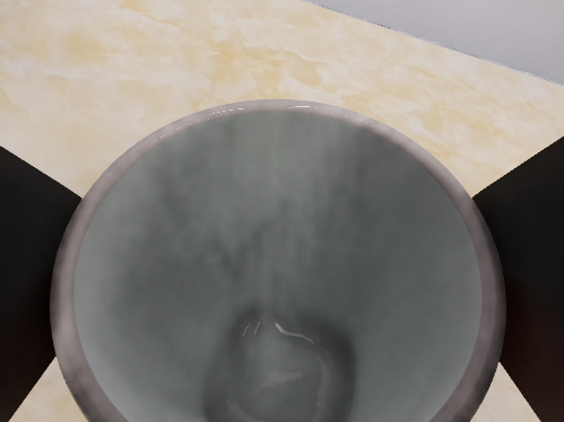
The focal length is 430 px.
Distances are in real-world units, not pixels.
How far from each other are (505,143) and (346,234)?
0.267 meters

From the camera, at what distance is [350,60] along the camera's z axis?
0.317 m

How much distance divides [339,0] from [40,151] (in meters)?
0.272

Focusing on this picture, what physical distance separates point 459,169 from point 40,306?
0.921 feet

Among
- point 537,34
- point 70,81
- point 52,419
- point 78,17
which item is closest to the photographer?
point 52,419

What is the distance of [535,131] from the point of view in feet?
1.122

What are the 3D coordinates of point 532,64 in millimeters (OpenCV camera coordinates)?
(239, -140, 404)

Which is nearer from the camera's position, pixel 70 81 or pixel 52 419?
pixel 52 419

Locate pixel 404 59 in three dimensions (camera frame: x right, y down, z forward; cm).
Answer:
(9.7, -12.2, 33.8)

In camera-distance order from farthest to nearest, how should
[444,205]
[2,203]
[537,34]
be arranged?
[537,34]
[444,205]
[2,203]

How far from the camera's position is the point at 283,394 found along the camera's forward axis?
13.2 centimetres

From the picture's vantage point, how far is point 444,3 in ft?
1.171

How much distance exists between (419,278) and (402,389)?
24 millimetres

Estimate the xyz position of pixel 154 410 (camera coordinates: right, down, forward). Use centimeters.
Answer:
(-2.5, 4.0, 8.8)

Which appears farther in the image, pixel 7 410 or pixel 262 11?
pixel 262 11

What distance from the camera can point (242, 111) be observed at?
86mm

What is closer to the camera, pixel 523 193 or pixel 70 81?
pixel 523 193

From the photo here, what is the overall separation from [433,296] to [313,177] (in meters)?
0.037

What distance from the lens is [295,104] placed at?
86 millimetres

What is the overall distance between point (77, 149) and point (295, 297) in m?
0.145

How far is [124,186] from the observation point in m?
0.079

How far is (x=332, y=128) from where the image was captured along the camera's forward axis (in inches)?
3.45

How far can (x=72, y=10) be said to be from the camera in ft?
0.851
